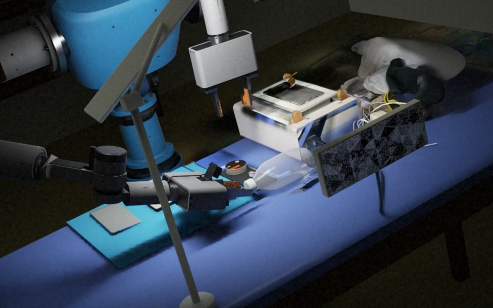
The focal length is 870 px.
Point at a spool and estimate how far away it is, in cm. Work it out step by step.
Position in the image: (237, 168)
Edge pixels: (226, 169), (245, 165)
Apparent span = √((245 - 226)² + (169 - 165)²) = 19 px
Real span ≈ 4.5 cm
Depth = focal length × real span / apparent span = 870 × 4.5 / 19 = 206.1 cm
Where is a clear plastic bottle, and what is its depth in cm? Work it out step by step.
Position in the image: (283, 174)
Edge pixels: (276, 155), (290, 183)
Apparent span = √((290 - 276)² + (183 - 155)²) = 31 px
Real span ≈ 6.8 cm
Depth = focal length × real span / apparent span = 870 × 6.8 / 31 = 190.8 cm
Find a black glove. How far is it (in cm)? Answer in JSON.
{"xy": [423, 84], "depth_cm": 197.2}
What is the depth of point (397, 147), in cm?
158.5
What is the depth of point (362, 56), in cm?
219.5
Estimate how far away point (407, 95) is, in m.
1.974
